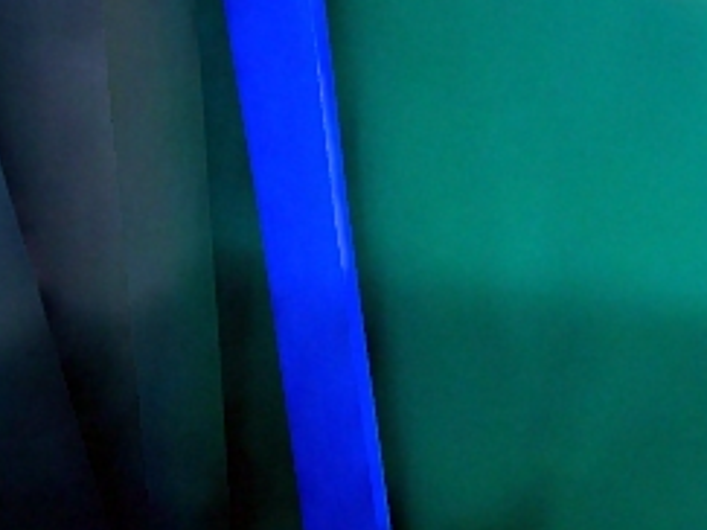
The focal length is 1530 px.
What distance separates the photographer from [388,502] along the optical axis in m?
0.163

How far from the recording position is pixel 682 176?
135 millimetres

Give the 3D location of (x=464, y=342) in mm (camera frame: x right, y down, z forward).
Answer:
(11, 8, 151)

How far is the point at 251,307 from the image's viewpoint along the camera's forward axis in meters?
0.158

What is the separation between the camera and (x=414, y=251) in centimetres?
14.8

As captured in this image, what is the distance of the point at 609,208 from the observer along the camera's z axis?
13.9cm

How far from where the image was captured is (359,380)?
0.498ft

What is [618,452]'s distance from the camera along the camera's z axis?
0.151 metres

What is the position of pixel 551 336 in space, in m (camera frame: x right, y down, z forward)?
(0.019, 0.007, 0.147)

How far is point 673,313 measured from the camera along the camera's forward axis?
0.465ft

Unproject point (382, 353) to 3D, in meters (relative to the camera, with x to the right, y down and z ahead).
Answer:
(0.003, 0.009, 0.155)

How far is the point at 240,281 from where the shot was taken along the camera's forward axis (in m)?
0.156
